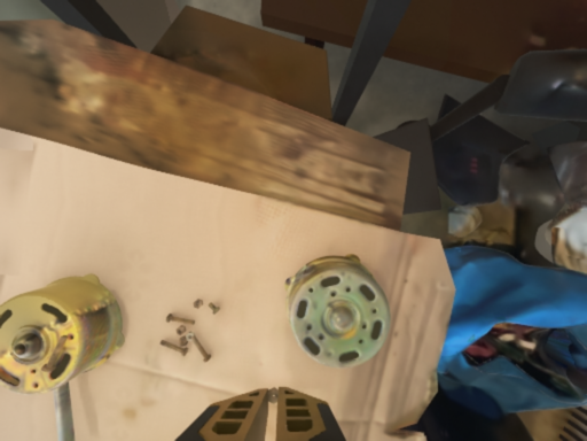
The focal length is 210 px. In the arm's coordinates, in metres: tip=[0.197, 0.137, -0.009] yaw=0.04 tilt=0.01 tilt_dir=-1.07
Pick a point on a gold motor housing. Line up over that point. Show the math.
Gold motor housing: pixel (28, 329)
Going straight down, the gripper lands at: (279, 346)
Error right in the picture ≈ -0.180 m
Error up in the picture ≈ 0.031 m
Picture right, in the arm's axes = (cos(yaw), sin(yaw)) = (cos(0.04), sin(0.04)) = (0.999, 0.040)
Picture up, in the arm's axes = (-sin(yaw), cos(yaw)) = (-0.040, 0.999)
Move = error right * picture right + error up * picture up = -0.180 * (0.999, 0.040) + 0.031 * (-0.040, 0.999) = (-0.181, 0.024) m
New position = tip + move = (0.197, 0.137) + (-0.181, 0.024) = (0.016, 0.161) m
Distance to move = sqrt((-0.181)^2 + 0.024^2) = 0.183 m
Lined up already (within 0.02 m)? 0.183 >= 0.02, so no
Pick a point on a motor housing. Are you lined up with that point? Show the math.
Motor housing: pixel (334, 286)
Going straight down, the gripper lands at: (279, 346)
Error right in the picture ≈ 0.042 m
Error up in the picture ≈ 0.061 m
Picture right, in the arm's axes = (cos(yaw), sin(yaw)) = (cos(0.04), sin(0.04)) = (0.999, 0.040)
Picture up, in the arm's axes = (-sin(yaw), cos(yaw)) = (-0.040, 0.999)
Move = error right * picture right + error up * picture up = 0.042 * (0.999, 0.040) + 0.061 * (-0.040, 0.999) = (0.040, 0.063) m
New position = tip + move = (0.197, 0.137) + (0.040, 0.063) = (0.237, 0.200) m
Distance to move = sqrt(0.040^2 + 0.063^2) = 0.075 m
Lined up (within 0.02 m)? 0.075 >= 0.02, so no
